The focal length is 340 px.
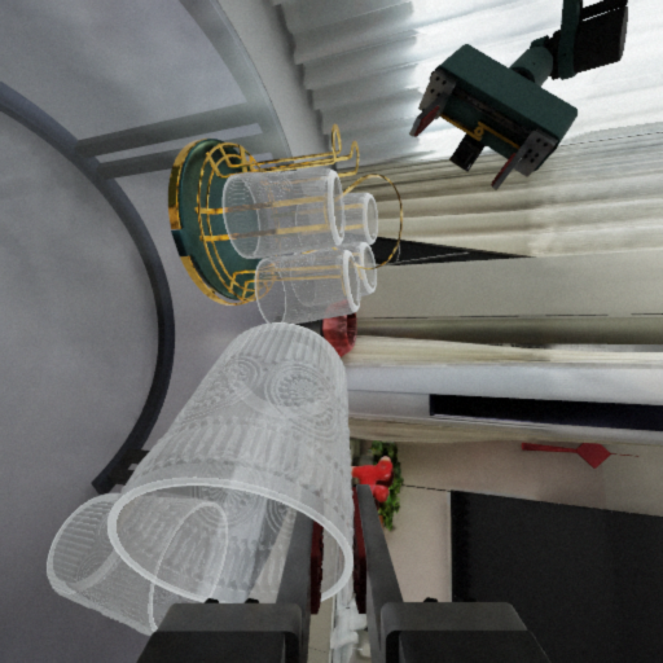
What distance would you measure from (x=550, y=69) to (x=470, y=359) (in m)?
1.132

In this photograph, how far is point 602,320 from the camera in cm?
136.6

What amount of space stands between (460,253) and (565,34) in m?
1.432

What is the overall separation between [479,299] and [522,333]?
312mm

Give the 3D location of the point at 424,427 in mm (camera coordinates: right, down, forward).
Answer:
(431, 449, 1598)

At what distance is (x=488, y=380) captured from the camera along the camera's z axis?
4.601 ft

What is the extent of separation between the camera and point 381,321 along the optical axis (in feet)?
5.287

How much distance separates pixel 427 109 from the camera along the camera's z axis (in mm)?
339

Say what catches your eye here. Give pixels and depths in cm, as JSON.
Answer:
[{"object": "gold cup rack", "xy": [192, 269], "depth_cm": 36.5}, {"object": "clear glass tumbler", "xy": [286, 210], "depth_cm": 29.2}]

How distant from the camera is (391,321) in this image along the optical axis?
1599mm

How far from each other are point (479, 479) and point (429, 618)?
6.521ft

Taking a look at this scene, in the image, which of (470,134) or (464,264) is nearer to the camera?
(470,134)

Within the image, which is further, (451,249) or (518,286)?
(451,249)

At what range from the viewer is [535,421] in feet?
4.614

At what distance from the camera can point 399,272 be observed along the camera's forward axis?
1.640 meters

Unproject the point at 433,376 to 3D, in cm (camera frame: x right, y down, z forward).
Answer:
(43.4, 19.1, 146.7)

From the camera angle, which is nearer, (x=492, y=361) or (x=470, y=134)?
(x=470, y=134)

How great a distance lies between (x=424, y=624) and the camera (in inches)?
2.42
